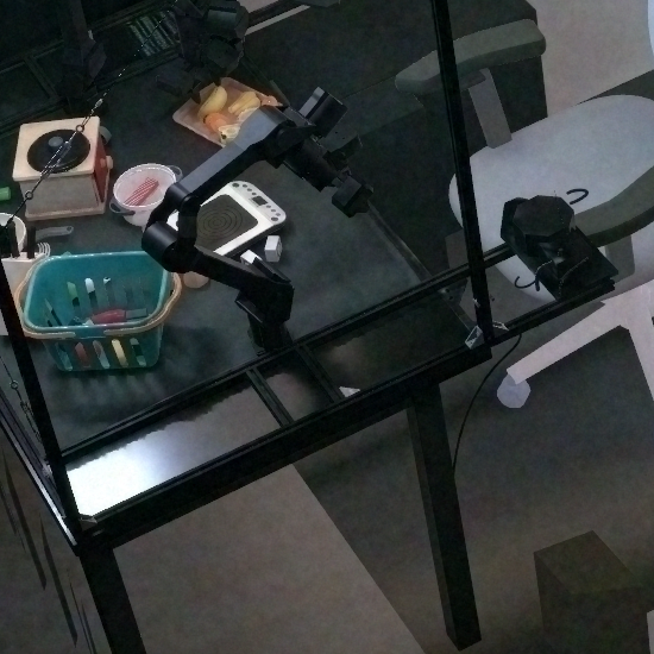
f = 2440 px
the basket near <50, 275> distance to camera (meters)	4.17
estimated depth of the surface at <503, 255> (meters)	4.18
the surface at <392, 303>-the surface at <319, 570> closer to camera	surface at <392, 303>
